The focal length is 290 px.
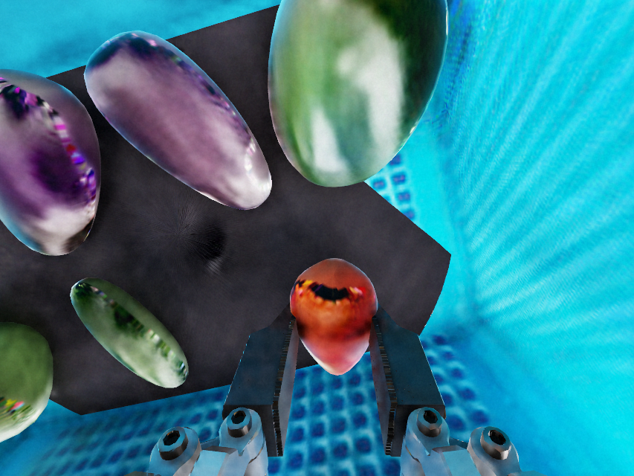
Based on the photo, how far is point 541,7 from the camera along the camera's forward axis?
0.073 metres

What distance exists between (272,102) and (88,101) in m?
0.099

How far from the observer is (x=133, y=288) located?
0.172m

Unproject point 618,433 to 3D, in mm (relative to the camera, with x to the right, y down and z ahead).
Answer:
(99, 64, 90)

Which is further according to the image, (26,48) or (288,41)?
(26,48)

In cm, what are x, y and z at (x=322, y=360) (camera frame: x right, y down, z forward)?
(0.2, 4.7, 11.2)

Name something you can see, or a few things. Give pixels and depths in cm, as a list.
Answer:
- red pepper [319, 303]: 9.7 cm
- eggplant [16, 165]: 11.3 cm
- cucumber [128, 341]: 15.0 cm

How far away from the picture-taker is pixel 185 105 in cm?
10.8

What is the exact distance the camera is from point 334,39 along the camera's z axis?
0.081m

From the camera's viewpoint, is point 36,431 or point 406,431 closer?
point 406,431

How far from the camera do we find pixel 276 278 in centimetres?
16.5

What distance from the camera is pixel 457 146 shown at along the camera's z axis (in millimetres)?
132

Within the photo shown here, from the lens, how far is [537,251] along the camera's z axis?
10.1 centimetres

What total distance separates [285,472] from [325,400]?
3.7 centimetres

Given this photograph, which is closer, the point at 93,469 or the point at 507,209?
the point at 507,209

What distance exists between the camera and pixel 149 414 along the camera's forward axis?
7.41 inches

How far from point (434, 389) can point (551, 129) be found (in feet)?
0.264

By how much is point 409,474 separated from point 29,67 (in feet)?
0.703
